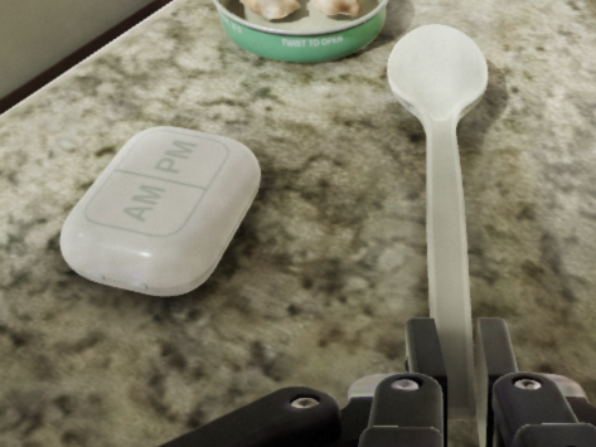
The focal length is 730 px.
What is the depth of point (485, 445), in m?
0.140
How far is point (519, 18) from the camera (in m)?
0.325
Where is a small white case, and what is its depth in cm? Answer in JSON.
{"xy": [199, 194], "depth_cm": 20.7}
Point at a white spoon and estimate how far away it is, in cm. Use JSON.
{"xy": [437, 86], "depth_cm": 27.3}
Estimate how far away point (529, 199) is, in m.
0.244
